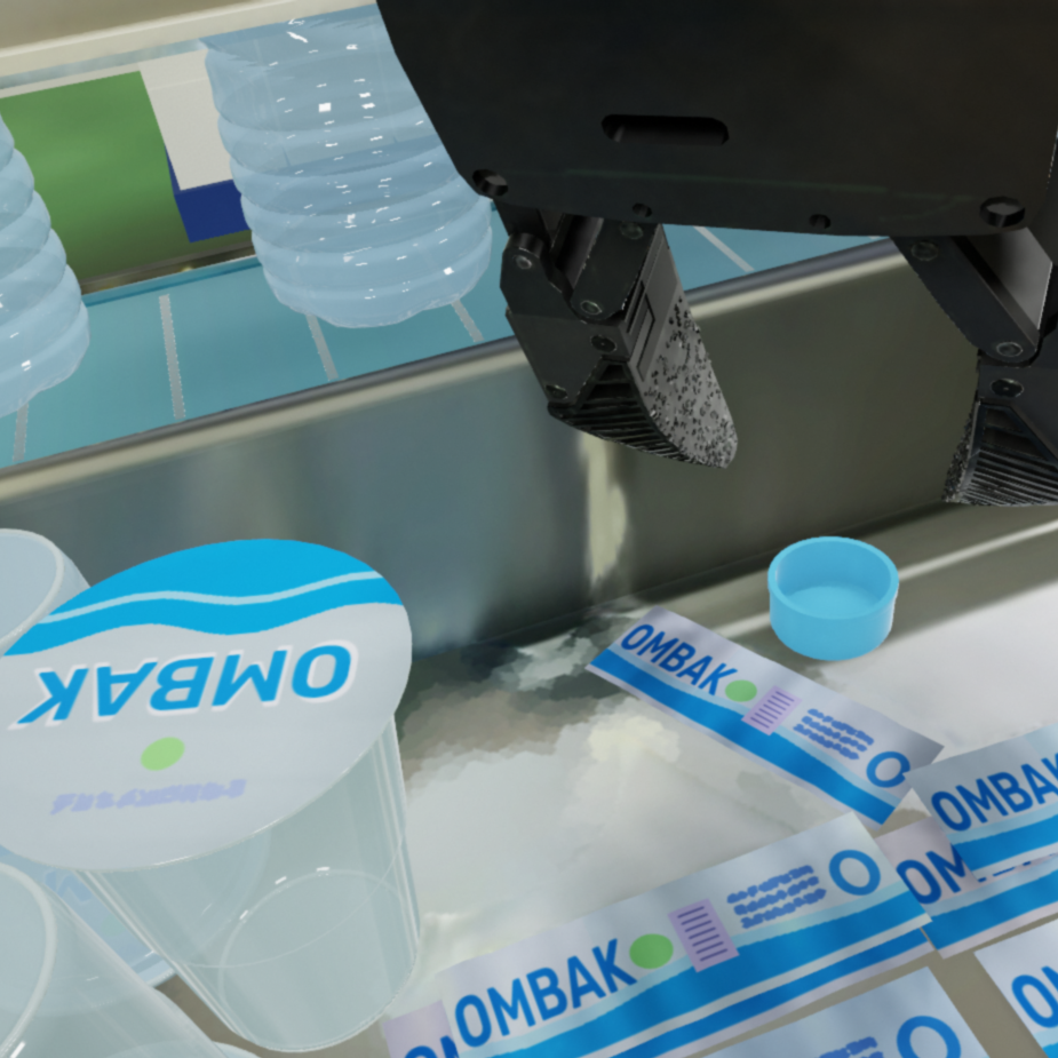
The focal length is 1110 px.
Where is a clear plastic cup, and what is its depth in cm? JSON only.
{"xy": [228, 859], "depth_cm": 16.9}
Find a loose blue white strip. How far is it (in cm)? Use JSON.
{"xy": [834, 747], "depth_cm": 26.7}
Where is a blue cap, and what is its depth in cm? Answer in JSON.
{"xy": [824, 593], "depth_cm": 30.8}
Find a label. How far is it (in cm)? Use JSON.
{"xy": [984, 812], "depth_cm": 24.7}
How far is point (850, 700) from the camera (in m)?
0.278
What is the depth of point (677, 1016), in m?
0.219
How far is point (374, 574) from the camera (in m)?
0.201
